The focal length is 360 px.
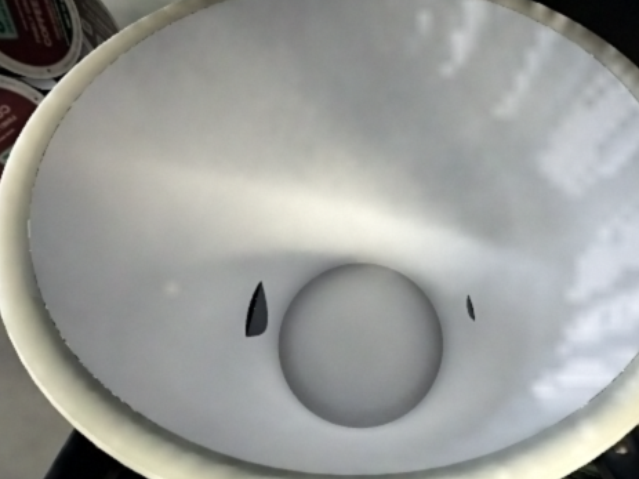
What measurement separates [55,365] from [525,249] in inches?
3.22

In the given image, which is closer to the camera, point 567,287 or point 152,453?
point 152,453

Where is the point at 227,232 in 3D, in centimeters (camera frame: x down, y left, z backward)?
(-0.2, 2.3, -9.9)

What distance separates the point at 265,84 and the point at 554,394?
8.0 centimetres

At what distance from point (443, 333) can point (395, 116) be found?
0.268 feet

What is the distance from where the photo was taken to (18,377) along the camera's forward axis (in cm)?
20.4

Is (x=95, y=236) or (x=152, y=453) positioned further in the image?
(x=95, y=236)

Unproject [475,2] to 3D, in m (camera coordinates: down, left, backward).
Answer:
(-0.046, -0.030, -0.066)

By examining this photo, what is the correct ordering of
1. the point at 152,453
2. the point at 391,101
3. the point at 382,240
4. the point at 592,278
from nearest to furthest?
the point at 152,453, the point at 592,278, the point at 391,101, the point at 382,240

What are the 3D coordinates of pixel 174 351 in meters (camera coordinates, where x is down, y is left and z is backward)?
(0.018, 0.022, -0.061)

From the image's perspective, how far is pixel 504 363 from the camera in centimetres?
6.8

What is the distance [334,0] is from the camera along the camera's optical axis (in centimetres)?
7.5

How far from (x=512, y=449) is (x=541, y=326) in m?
0.041

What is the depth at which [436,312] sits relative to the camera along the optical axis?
0.450ft

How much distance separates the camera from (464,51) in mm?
74

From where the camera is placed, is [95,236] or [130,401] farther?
[95,236]

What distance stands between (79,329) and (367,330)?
0.353 ft

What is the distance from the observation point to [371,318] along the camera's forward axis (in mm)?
139

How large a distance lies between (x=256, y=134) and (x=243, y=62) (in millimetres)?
17

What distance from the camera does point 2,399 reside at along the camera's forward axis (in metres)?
0.199

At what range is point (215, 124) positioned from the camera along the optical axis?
0.083 metres

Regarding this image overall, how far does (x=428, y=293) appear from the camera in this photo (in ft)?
0.457

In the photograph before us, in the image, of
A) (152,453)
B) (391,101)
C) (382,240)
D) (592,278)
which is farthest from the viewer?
(382,240)
